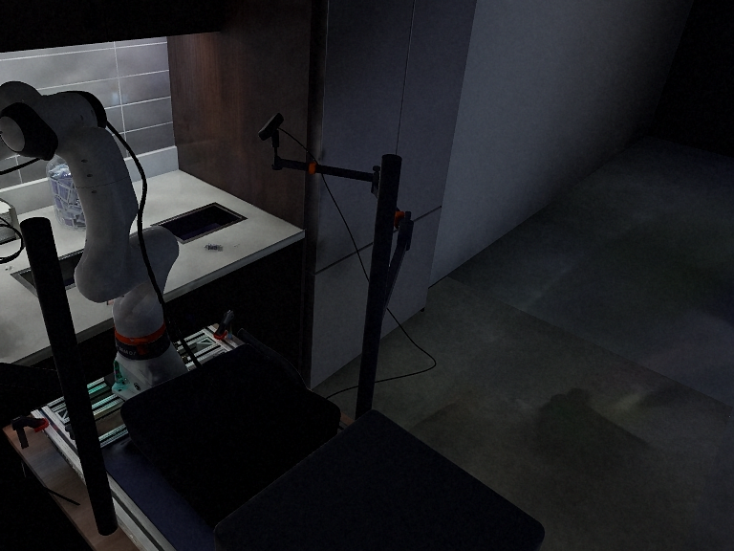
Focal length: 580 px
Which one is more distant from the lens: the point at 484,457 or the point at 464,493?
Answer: point at 484,457
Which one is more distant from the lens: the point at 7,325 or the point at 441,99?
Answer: point at 441,99
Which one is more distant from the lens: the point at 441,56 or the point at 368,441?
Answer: point at 441,56
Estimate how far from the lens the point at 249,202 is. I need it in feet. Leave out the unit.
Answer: 7.4
